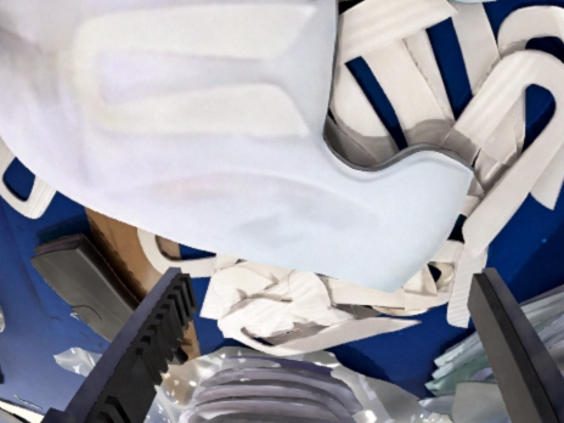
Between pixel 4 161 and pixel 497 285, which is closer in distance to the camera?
pixel 497 285

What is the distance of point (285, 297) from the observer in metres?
0.28

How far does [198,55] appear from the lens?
0.17 metres

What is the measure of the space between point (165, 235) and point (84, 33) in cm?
13.2

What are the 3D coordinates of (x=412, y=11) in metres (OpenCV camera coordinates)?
(0.057, -0.094, 0.155)

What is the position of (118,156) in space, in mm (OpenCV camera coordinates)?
(-97, -32, 211)

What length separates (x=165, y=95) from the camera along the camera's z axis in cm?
18.4

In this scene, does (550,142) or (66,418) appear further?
(550,142)

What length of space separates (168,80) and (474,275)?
0.16 meters

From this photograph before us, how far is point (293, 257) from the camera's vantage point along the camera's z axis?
0.24m

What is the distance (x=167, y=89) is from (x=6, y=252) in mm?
291

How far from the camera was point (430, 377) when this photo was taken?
1.231ft

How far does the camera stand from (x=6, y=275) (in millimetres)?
357

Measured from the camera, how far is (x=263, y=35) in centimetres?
16.2

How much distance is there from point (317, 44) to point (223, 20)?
4.5 centimetres

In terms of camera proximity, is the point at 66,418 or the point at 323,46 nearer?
the point at 66,418

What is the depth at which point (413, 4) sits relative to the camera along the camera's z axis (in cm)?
15.2

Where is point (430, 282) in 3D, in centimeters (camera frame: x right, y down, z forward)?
(10.2, 5.0, 24.8)

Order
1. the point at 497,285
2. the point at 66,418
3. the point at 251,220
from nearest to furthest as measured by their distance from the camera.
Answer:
1. the point at 66,418
2. the point at 497,285
3. the point at 251,220

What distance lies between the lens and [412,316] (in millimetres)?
306

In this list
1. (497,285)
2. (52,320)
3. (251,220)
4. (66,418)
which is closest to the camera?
(66,418)

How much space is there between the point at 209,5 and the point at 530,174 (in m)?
0.20

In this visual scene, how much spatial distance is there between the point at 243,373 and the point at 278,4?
30.8cm
